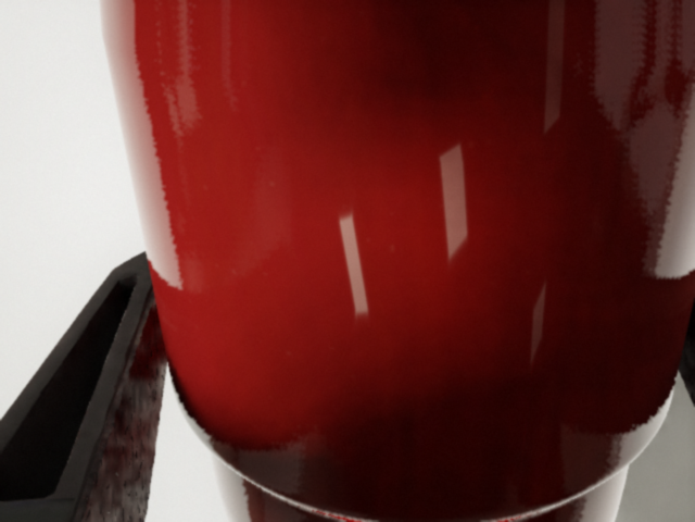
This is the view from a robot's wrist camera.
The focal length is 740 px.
[request] Which is more close to camera, the point at (610, 399) or the point at (143, 261)? Reply in plain English.
[reply] The point at (610, 399) is in front.
[request] What's the depth of the point at (129, 197) in this frame? Reply in plain English.
[reply] Estimated at 6.2 in.
[request] What's the 3D distance the point at (166, 393) to the point at (245, 510)? Reply in plain English.
[reply] My estimate is 2.7 in.
[request] What is the true 3D distance from the point at (143, 261) to the point at (340, 91)? Reply in plain English.
[reply] Approximately 2.5 in.
[request] distance camera the point at (166, 393)
Reply in plain English.
[reply] Depth: 6.6 in.
